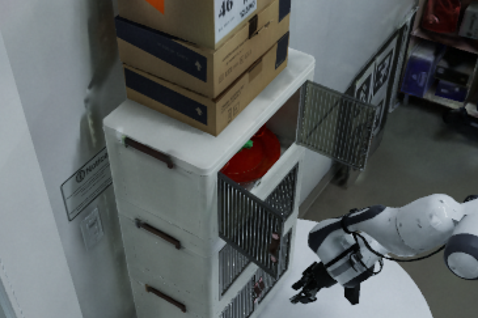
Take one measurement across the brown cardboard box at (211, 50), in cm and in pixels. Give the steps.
Physical size ≈ 33.5 cm
Edge pixels: (120, 60), (272, 45)
Size in the image = √((272 − 120)² + (60 − 45)²) = 153 px
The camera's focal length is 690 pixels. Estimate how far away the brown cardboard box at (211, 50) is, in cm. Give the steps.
Distance = focal length × physical size / size in the image = 690 × 33.5 / 153 = 151.1 cm
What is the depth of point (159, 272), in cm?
182.9
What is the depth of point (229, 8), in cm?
131.8
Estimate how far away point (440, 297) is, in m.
3.063
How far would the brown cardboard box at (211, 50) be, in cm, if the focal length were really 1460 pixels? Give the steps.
Distance = focal length × physical size / size in the image = 1460 × 33.5 / 153 = 319.7 cm
